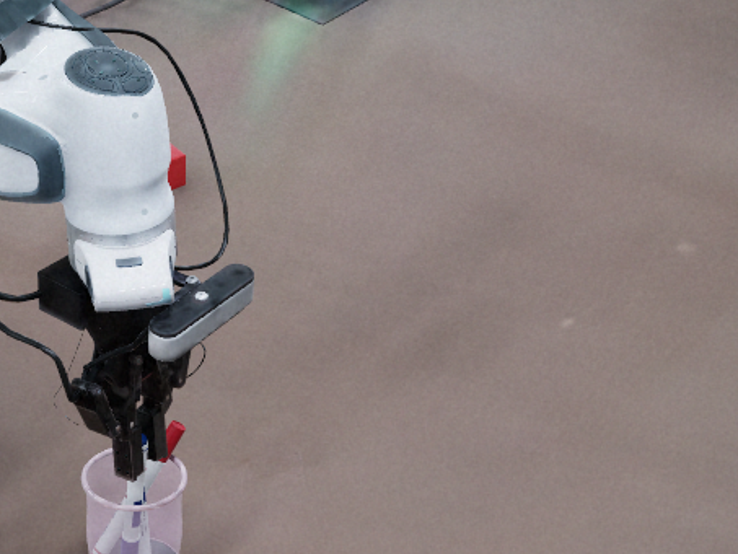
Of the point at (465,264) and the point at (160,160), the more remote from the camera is the point at (465,264).
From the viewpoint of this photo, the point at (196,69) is 4.5m away.
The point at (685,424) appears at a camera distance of 4.0m.
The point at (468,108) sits 4.5m from the camera.
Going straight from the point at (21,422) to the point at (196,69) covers 0.6m.
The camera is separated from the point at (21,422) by 4.0m.
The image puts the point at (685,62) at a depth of 4.5m.
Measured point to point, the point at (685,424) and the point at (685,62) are 0.6m apart.
